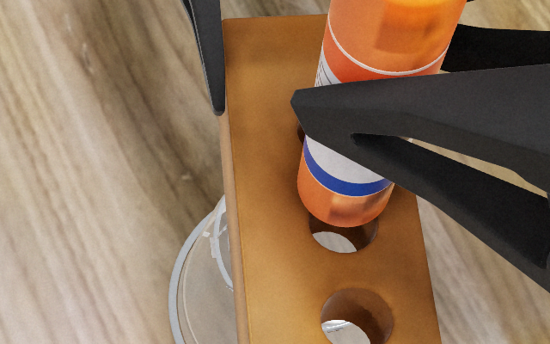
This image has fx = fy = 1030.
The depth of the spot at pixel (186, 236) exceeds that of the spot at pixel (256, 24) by 65 millimetres.
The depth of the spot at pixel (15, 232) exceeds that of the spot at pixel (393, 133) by 160 millimetres.
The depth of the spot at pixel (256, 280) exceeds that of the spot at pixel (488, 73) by 84 millimetres.
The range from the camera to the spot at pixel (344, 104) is 214 millimetres.
